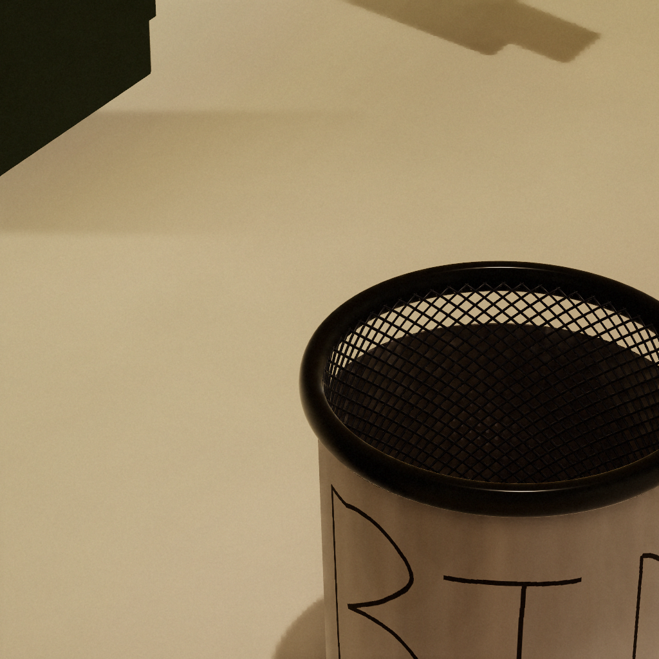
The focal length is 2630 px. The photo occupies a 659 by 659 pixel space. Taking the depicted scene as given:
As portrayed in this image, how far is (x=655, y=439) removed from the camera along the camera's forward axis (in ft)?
1.987

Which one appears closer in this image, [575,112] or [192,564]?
[192,564]

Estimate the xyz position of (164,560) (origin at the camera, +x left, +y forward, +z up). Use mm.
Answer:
(42, 676, -59)

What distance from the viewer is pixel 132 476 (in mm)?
706

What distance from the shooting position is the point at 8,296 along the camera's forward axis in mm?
782

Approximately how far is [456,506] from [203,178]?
0.322m

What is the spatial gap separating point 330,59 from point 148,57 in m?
0.465

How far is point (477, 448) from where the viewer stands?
0.631 meters

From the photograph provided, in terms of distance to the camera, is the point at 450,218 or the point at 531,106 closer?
the point at 450,218

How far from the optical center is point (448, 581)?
0.554 m

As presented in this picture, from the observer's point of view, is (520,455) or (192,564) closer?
(520,455)

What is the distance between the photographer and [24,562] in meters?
0.675

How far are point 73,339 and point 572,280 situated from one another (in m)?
0.206

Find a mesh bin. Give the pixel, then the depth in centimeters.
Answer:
(537, 499), 53.4 centimeters

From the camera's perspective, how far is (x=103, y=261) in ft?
2.618

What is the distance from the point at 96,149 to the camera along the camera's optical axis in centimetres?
85.6

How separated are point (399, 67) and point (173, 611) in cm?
30.0

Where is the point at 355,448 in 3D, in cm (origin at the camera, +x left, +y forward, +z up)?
(-0.5, 54.6, -2.5)
